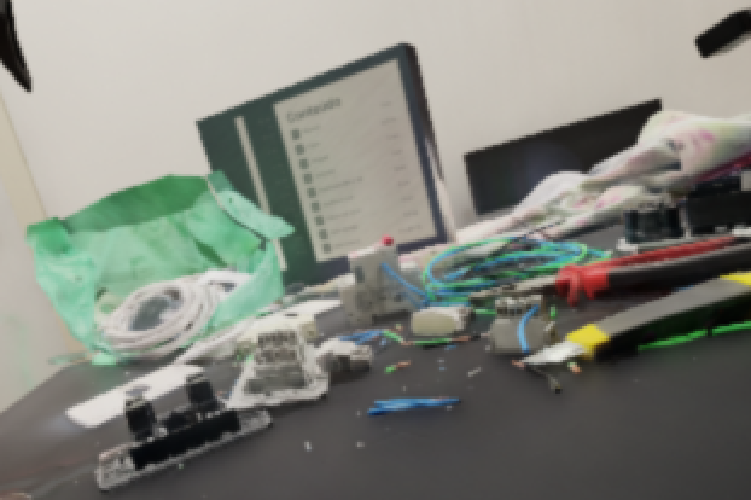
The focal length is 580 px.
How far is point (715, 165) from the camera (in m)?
0.630
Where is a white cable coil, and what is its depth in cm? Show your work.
Pixel: (126, 315)
Endpoints: (111, 345), (217, 285)
Apparent size = √((217 − 111)² + (345 − 285)²) = 122 px
Physical size ≈ 14.6 cm
Depth = focal length × physical size ÷ apparent size = 580 × 14.6 ÷ 122 = 69.4 cm
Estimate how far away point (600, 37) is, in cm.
104.7
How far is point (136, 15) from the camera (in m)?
1.062
